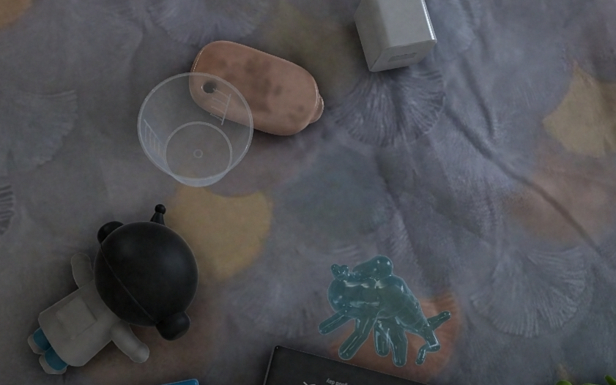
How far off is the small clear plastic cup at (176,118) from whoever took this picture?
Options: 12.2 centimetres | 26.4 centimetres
26.4 centimetres
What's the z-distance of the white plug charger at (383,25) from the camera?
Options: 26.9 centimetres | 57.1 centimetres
26.9 centimetres
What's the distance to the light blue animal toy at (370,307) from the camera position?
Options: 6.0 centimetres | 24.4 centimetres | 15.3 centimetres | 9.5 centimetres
24.4 centimetres
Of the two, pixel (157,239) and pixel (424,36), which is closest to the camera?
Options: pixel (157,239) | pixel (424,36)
pixel (157,239)
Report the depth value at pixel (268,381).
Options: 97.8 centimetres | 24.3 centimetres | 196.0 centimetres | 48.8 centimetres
24.3 centimetres
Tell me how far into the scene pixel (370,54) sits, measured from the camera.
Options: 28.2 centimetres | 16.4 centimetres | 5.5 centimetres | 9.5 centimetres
28.2 centimetres
